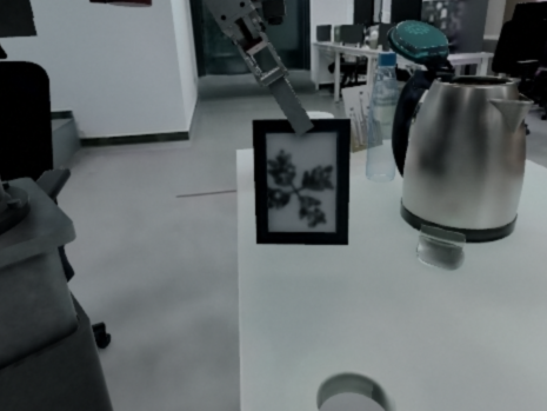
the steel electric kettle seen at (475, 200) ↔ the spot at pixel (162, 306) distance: 1.41 metres
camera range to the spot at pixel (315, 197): 0.47 metres
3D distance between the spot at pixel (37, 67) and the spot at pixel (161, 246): 1.08 metres
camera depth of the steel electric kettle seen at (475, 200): 0.50 metres
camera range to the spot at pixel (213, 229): 2.23 metres
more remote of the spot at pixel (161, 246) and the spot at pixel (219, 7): the spot at pixel (161, 246)
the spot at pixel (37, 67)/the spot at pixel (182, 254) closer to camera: the spot at pixel (37, 67)
